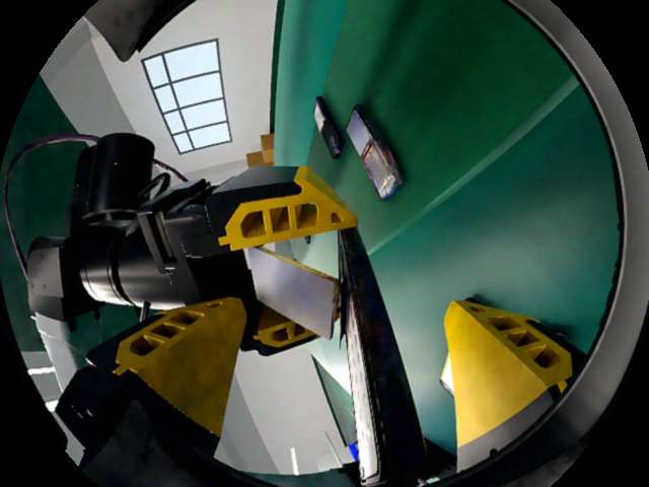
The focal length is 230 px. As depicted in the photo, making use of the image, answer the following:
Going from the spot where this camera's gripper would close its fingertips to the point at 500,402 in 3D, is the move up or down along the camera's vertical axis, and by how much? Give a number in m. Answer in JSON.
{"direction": "down", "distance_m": 0.017}

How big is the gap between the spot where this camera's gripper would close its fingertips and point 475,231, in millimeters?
123

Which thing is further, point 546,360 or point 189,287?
point 189,287

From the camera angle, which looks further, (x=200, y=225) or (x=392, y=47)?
(x=392, y=47)

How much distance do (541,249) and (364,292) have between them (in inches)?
4.85

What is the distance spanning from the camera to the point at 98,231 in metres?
0.122

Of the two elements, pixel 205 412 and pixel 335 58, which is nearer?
pixel 205 412

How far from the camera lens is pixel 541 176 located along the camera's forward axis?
8.5 centimetres

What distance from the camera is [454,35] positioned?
0.316ft

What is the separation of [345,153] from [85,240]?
0.336 meters

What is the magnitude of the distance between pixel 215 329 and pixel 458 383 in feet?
0.326

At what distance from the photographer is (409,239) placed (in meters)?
0.233

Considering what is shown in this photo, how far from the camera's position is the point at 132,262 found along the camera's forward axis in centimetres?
9.9

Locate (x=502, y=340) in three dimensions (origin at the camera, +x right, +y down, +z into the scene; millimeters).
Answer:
(54, 29, 50)

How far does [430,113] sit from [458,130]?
0.033 meters

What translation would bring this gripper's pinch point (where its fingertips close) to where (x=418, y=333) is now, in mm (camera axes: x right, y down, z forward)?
(105, 79, 151)

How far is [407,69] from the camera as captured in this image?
156 mm

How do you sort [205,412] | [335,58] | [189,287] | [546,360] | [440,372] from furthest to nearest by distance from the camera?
1. [335,58]
2. [440,372]
3. [189,287]
4. [205,412]
5. [546,360]

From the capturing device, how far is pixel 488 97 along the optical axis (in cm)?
10.0

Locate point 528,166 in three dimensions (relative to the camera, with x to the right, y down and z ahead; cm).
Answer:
(12.1, -4.5, 9.2)

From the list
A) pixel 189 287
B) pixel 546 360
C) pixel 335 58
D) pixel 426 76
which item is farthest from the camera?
pixel 335 58

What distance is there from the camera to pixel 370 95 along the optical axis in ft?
0.729

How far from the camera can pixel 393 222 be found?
0.254 meters

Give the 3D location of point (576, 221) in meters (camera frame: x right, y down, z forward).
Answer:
(0.135, -0.012, 0.068)

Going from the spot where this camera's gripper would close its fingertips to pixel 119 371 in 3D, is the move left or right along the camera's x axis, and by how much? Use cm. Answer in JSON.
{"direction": "left", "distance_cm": 6.2}

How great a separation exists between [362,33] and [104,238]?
1.064 feet

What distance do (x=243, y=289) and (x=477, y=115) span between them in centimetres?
20.2
